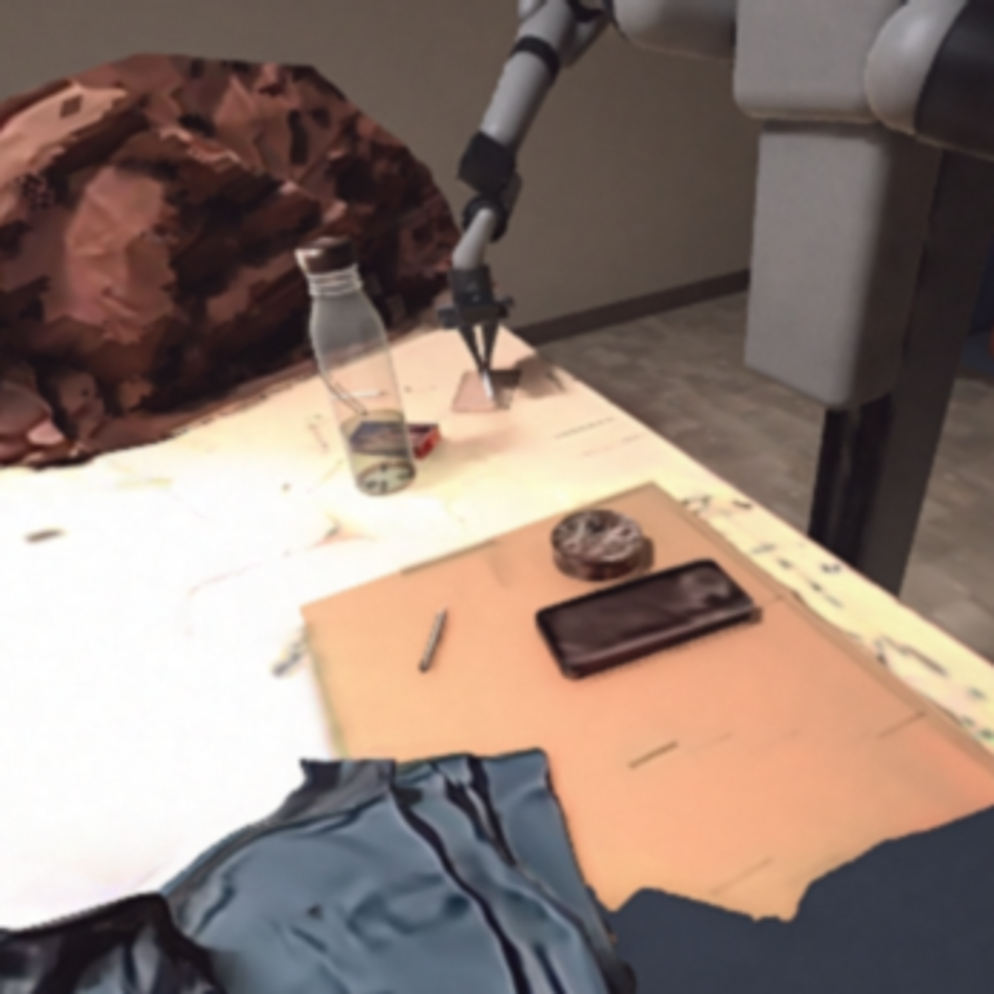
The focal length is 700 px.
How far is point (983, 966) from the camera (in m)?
0.337
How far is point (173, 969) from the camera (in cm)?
31.1
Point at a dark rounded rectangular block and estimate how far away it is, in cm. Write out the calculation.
Position in the image: (617, 640)
Endpoints: (547, 648), (738, 585)
Span in pixels = √((738 - 547)² + (648 - 585)²) = 201 px
Physical span ≈ 16.9 cm
Depth = focal length × physical span / span in pixels = 700 × 16.9 / 201 = 58.9 cm
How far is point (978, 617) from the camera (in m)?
1.783
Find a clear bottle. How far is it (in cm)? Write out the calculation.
Position in the image: (368, 445)
Endpoints: (323, 272), (397, 492)
Span in pixels = √((397 - 323)² + (492 - 272)²) = 232 px
Physical span ≈ 23.6 cm
Depth = focal length × physical span / span in pixels = 700 × 23.6 / 232 = 71.2 cm
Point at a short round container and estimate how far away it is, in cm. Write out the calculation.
Position in the image: (597, 539)
Endpoints: (549, 545), (640, 545)
Span in pixels = 640 - 549 = 91 px
Physical span ≈ 8.1 cm
Depth = focal length × physical span / span in pixels = 700 × 8.1 / 91 = 62.3 cm
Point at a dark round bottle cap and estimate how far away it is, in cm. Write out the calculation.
Position in the image: (345, 256)
Endpoints: (298, 262), (355, 248)
Span in pixels = √((355 - 298)² + (262 - 248)²) = 59 px
Physical span ≈ 5.5 cm
Depth = focal length × physical span / span in pixels = 700 × 5.5 / 59 = 65.3 cm
